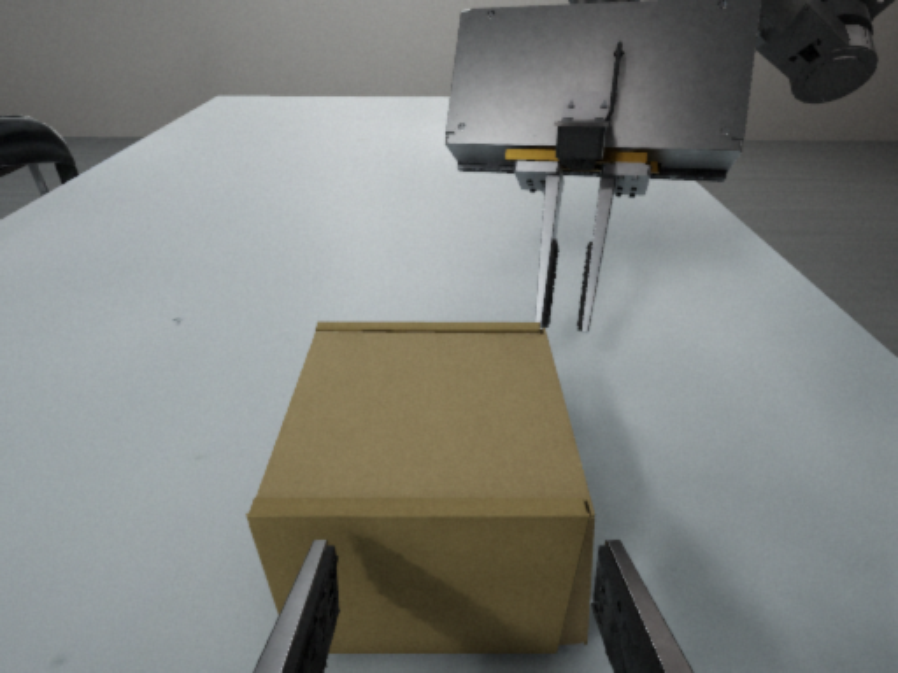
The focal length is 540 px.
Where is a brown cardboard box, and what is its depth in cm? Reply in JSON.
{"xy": [418, 491], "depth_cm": 16.4}
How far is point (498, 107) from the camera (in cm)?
31.8
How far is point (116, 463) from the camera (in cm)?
28.0
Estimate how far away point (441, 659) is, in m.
0.201
